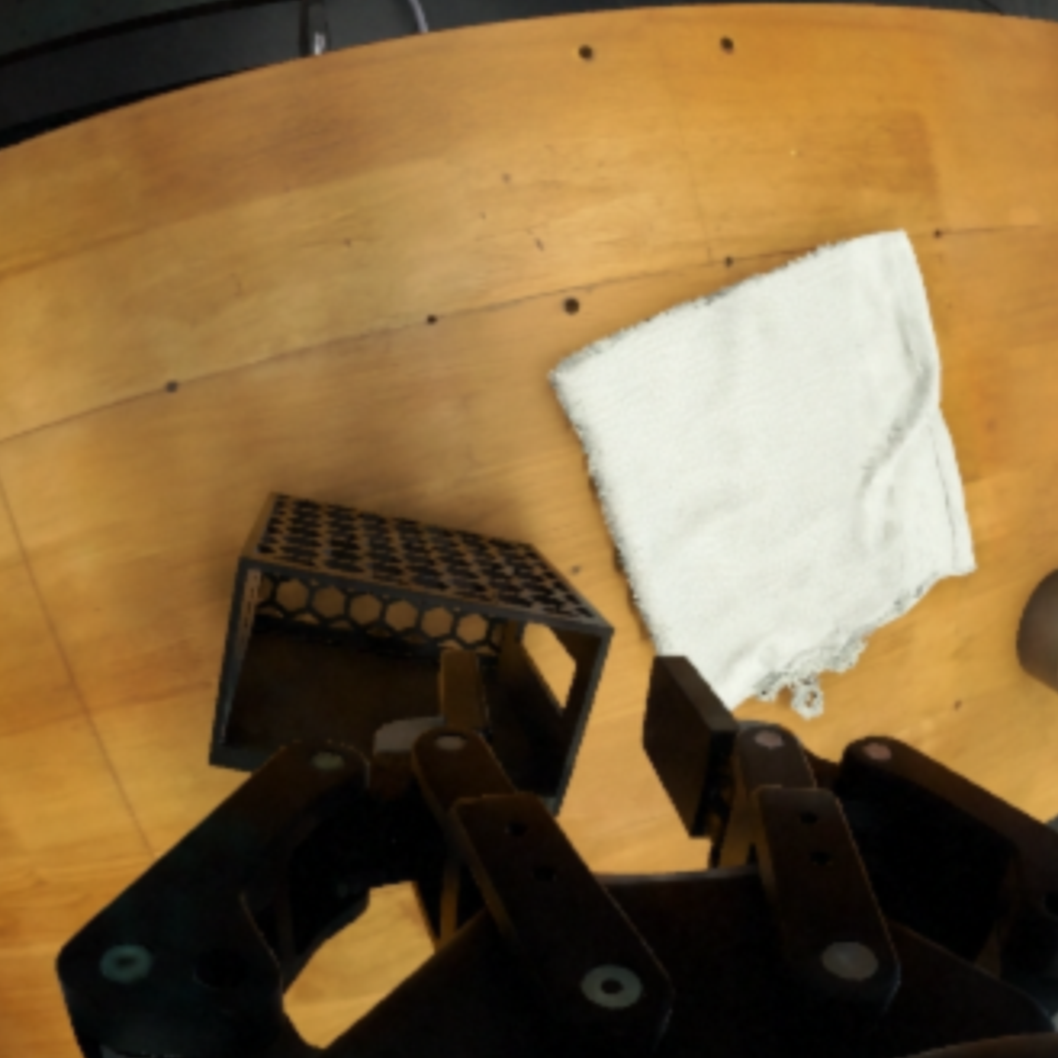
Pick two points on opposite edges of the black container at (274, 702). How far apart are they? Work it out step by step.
True size: about 13.3 cm
Opposite edges: (228, 626), (594, 693)
Size in the image = sqrt((594 - 228)^2 + (693 - 626)^2) = 372 px
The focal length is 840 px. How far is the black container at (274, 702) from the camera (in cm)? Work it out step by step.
Distance from the camera = focal length * true size / size in the image = 840 * 13.3 / 372 = 30.0 cm
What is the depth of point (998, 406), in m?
0.432
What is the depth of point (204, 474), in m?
0.395
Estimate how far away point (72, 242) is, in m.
0.360
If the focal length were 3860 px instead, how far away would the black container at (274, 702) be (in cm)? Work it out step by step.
Distance from the camera = focal length * true size / size in the image = 3860 * 13.3 / 372 = 138.0 cm
